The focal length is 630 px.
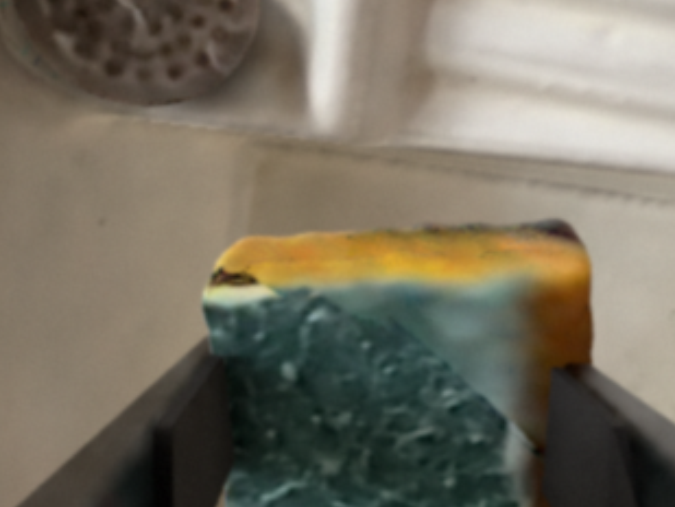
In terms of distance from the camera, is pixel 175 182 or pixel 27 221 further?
pixel 175 182

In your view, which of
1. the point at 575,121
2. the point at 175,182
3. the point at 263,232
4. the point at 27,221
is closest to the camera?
the point at 27,221

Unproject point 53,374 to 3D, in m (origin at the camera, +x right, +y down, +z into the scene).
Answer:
(-0.097, 0.041, 0.223)

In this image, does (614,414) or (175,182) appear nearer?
(614,414)

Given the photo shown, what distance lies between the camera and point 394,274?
0.399 ft

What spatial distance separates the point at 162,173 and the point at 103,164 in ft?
0.178

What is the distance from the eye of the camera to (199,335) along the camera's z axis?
380mm

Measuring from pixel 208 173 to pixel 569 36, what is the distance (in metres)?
0.211

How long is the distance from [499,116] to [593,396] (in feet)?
0.419

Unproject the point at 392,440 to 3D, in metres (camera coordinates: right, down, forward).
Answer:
(0.012, 0.040, 0.140)

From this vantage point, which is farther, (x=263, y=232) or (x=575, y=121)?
(x=263, y=232)

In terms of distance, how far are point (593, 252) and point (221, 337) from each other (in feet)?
1.136

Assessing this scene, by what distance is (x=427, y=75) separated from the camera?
0.672 feet

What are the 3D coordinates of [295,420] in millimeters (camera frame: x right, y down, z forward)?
(-9, 36, 142)

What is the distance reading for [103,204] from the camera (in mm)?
236

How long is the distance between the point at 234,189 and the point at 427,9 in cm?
22.8

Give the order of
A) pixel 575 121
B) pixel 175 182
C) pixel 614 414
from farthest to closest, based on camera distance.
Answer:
pixel 175 182
pixel 575 121
pixel 614 414

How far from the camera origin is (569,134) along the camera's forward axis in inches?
8.51

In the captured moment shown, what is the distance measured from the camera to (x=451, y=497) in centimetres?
14.0

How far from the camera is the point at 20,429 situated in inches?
8.22

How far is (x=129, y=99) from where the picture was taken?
0.573 ft

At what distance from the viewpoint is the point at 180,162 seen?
0.302 m

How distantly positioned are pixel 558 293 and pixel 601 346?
1.160 feet
